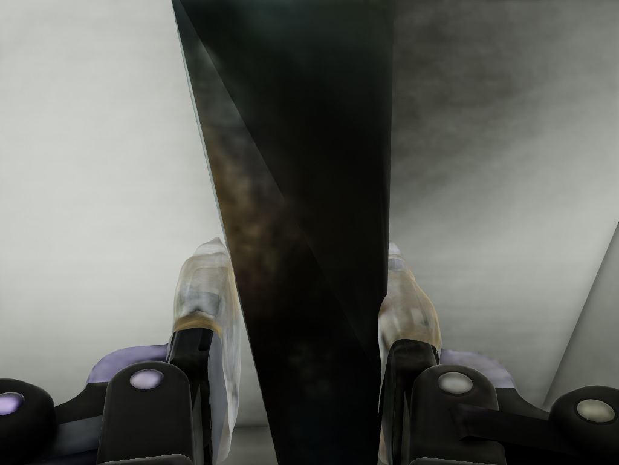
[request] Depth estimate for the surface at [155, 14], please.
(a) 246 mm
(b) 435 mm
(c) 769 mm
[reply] (a) 246 mm
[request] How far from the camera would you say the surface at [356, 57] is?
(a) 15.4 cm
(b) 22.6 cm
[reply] (a) 15.4 cm
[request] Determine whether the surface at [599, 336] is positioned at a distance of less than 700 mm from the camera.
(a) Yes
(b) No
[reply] (a) Yes
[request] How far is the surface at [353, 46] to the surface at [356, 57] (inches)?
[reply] 0.1 in
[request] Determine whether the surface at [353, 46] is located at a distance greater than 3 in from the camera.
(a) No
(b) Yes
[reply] (b) Yes
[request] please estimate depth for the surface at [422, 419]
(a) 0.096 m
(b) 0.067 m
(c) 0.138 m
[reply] (a) 0.096 m
